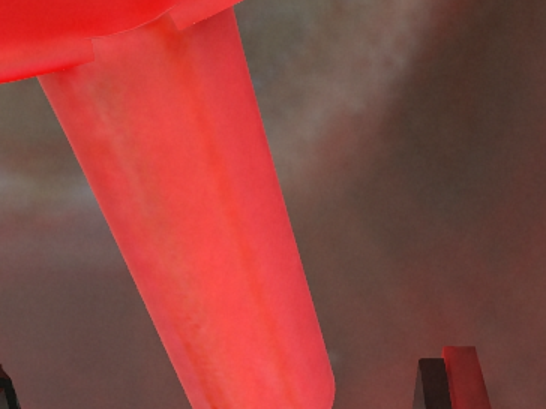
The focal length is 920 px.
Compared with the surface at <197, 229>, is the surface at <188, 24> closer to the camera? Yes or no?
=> Yes
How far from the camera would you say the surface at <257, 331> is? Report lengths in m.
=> 0.172 meters
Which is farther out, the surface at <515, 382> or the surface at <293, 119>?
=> The surface at <293, 119>
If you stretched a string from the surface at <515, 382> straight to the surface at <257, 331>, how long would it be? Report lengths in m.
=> 0.079 meters
